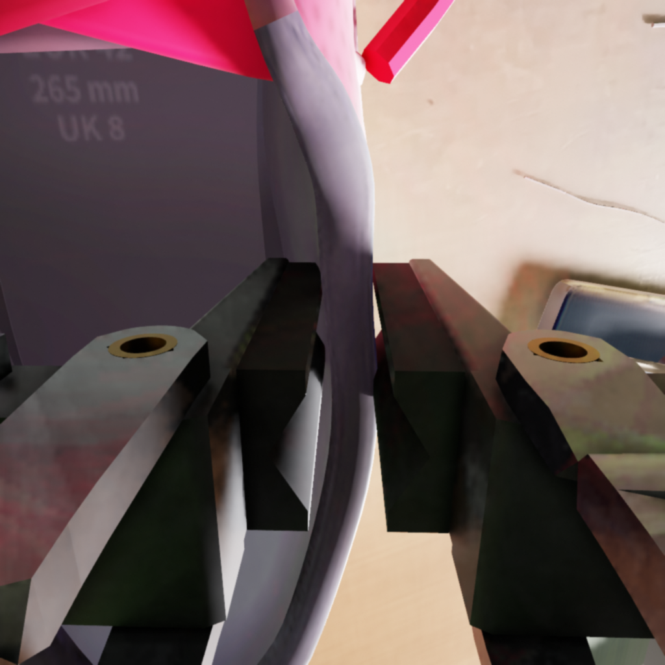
<question>From this vantage point, how far off is point 87,343, in mm? Format: JSON</question>
<answer>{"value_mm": 131}</answer>
<question>Please give distance of point 430,291 from point 315,555. (in mm) Format: JSON</question>
<answer>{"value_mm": 52}</answer>
<question>Where along the depth axis is point 330,173, counting from the camera, in mm? Format: JSON</question>
<answer>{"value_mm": 63}</answer>
<question>How far off is point 315,555 from whoever took this picture, in mm? Format: JSON</question>
<answer>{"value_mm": 93}</answer>
<question>Give me the range from the camera to point 119,201. (in mm) Format: JSON</question>
<answer>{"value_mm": 124}</answer>
<question>Quick sanity check: point 201,73 more than 60 mm out from the camera? Format: JSON</question>
<answer>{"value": true}</answer>
